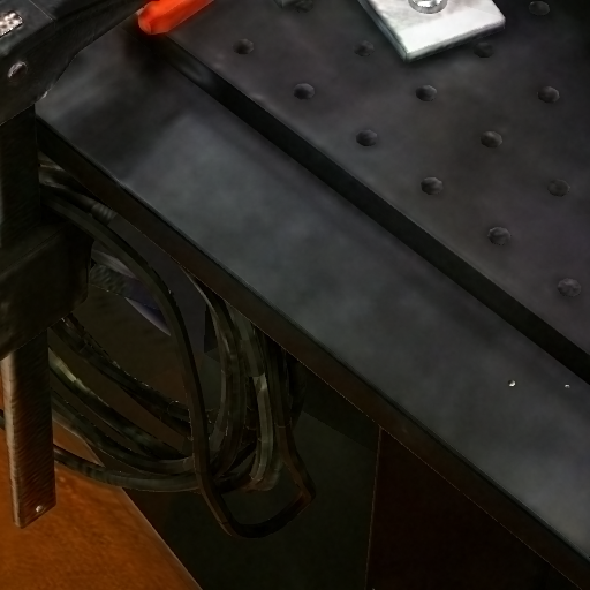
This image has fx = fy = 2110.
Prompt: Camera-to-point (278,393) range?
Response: 0.680 meters

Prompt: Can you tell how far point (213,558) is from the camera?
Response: 1.402 meters

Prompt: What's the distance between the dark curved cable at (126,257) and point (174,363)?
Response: 0.840 meters

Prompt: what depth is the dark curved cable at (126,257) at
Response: 0.663 meters

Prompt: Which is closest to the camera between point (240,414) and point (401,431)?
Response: point (401,431)

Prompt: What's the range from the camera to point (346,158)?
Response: 0.605 meters

